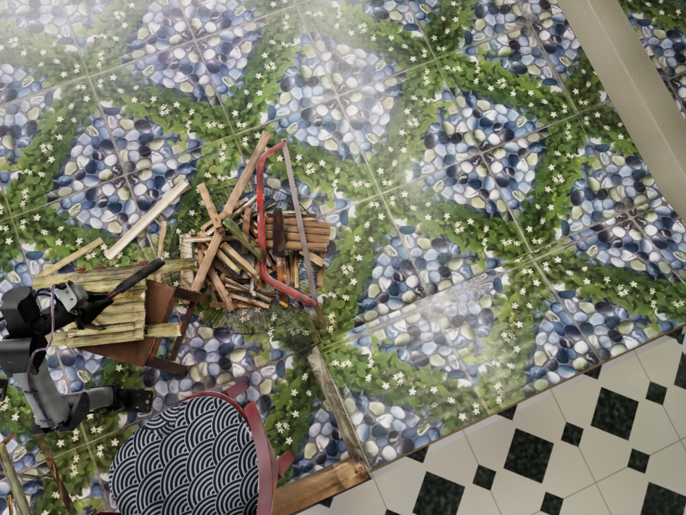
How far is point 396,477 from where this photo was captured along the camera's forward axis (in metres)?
1.560

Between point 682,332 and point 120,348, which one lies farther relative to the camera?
point 682,332

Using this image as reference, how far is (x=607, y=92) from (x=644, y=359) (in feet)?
3.225

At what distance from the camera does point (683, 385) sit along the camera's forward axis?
165.2 centimetres

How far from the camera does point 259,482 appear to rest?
1137 millimetres

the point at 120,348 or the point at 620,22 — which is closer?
the point at 120,348

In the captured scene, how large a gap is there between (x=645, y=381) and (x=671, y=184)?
70.0 centimetres

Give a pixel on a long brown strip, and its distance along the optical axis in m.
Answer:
[202,275], 1.728 m

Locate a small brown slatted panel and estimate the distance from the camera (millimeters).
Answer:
(319, 237), 1746 millimeters

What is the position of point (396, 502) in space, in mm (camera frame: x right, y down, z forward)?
(158, 718, 1547)

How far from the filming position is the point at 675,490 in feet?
5.223

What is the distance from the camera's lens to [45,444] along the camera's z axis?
1.434 meters

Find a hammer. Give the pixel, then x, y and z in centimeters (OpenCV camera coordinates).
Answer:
(159, 262), at (-46.1, 1.3, 132.3)

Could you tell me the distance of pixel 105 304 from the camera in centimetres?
130.0

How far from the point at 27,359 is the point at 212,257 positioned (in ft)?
2.312

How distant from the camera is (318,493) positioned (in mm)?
1542

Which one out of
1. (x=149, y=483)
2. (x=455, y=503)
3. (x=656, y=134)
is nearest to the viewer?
(x=149, y=483)

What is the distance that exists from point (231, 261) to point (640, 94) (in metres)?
1.515

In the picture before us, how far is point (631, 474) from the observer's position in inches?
62.77

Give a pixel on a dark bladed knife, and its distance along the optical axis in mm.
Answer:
(281, 249), 1745 mm

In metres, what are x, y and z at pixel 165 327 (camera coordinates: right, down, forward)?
(-0.462, 0.182, 1.370)
